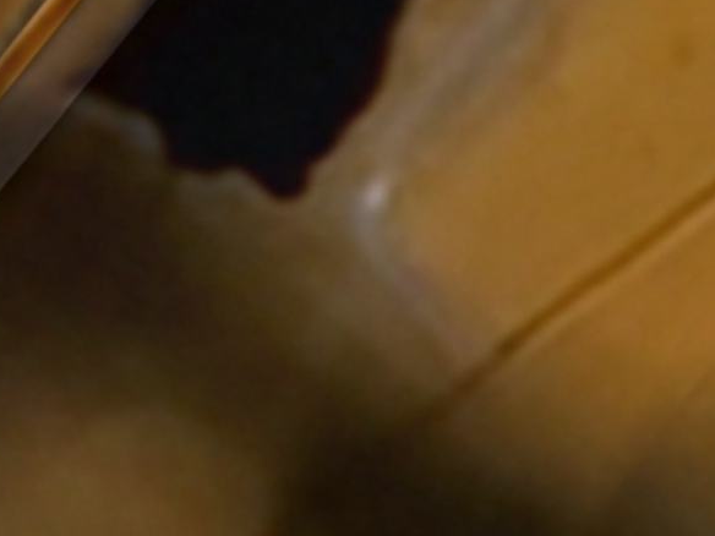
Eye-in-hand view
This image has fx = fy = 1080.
**How much distance separates the camera from the spot at pixel (265,307) in inches?**
5.7 in.

**Find the depth of the spot at pixel (203,257). I need it in inches.**
5.6 in.

**Please tell me the depth of the spot at pixel (116,320) as seen from the camera. I need it in inches.**
5.7 in.

**Could you estimate how far the spot at pixel (180,416) is from the camera in inches?**
5.7 in.

**Say the depth of the spot at pixel (457,167). I need it in inches.**
5.6 in.

